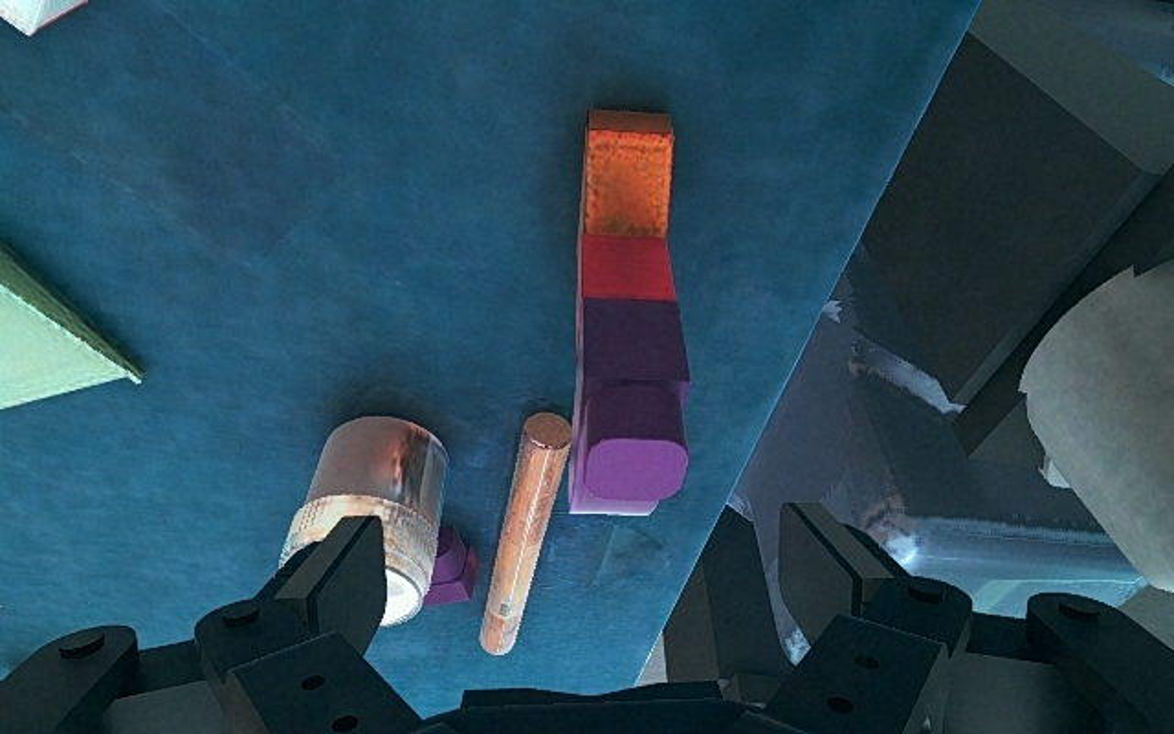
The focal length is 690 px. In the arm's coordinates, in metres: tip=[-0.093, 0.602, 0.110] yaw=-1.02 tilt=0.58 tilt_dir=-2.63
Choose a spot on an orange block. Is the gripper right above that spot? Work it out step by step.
Orange block: pixel (615, 171)
Spot straight below the gripper: (580, 164)
Offset right in the picture: about 0.013 m
Offset up in the picture: about 0.010 m
Picture right, in the arm's axes = (cos(yaw), sin(yaw)) = (cos(-1.02), sin(-1.02)) = (0.523, -0.852)
Picture up, in the arm's axes = (-sin(yaw), cos(yaw)) = (0.852, 0.523)
Move = offset right * picture right + offset up * picture up = 0.013 * (0.523, -0.852) + 0.010 * (0.852, 0.523) = (0.015, -0.006) m
New position = tip + move = (-0.093, 0.602) + (0.015, -0.006) = (-0.078, 0.596) m
Distance to move = sqrt(0.015^2 + (-0.006)^2) = 0.016 m
Lined up (within 0.02 m)? 0.016 < 0.02, so yes
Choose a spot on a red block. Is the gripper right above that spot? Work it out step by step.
Red block: pixel (608, 257)
Spot straight below the gripper: (580, 164)
Offset right in the picture: about 0.010 m
Offset up in the picture: about -0.009 m
Picture right, in the arm's axes = (cos(yaw), sin(yaw)) = (cos(-1.02), sin(-1.02)) = (0.523, -0.852)
Picture up, in the arm's axes = (-sin(yaw), cos(yaw)) = (0.852, 0.523)
Move = offset right * picture right + offset up * picture up = 0.010 * (0.523, -0.852) + (-0.009) * (0.852, 0.523) = (-0.002, -0.013) m
New position = tip + move = (-0.093, 0.602) + (-0.002, -0.013) = (-0.095, 0.589) m
Distance to move = sqrt((-0.002)^2 + (-0.013)^2) = 0.013 m
Lined up (within 0.02 m)? 0.013 < 0.02, so yes
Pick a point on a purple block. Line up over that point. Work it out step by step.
Purple block: pixel (624, 428)
Spot straight below the gripper: (580, 164)
Offset right in the picture: about 0.012 m
Offset up in the picture: about -0.011 m
Picture right, in the arm's axes = (cos(yaw), sin(yaw)) = (cos(-1.02), sin(-1.02)) = (0.523, -0.852)
Picture up, in the arm's axes = (-sin(yaw), cos(yaw)) = (0.852, 0.523)
Move = offset right * picture right + offset up * picture up = 0.012 * (0.523, -0.852) + (-0.011) * (0.852, 0.523) = (-0.003, -0.016) m
New position = tip + move = (-0.093, 0.602) + (-0.003, -0.016) = (-0.096, 0.586) m
Distance to move = sqrt((-0.003)^2 + (-0.016)^2) = 0.016 m
Already lined up (within 0.02 m)? 0.016 < 0.02, so yes
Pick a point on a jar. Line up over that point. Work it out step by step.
Jar: pixel (400, 454)
Spot straight below the gripper: (580, 164)
Offset right in the picture: about -0.094 m
Offset up in the picture: about -0.146 m
Picture right, in the arm's axes = (cos(yaw), sin(yaw)) = (cos(-1.02), sin(-1.02)) = (0.523, -0.852)
Picture up, in the arm's axes = (-sin(yaw), cos(yaw)) = (0.852, 0.523)
Move = offset right * picture right + offset up * picture up = -0.094 * (0.523, -0.852) + (-0.146) * (0.852, 0.523) = (-0.174, 0.004) m
New position = tip + move = (-0.093, 0.602) + (-0.174, 0.004) = (-0.267, 0.606) m
Distance to move = sqrt((-0.174)^2 + 0.004^2) = 0.174 m
Already lined up (within 0.02 m)? 0.174 >= 0.02, so no
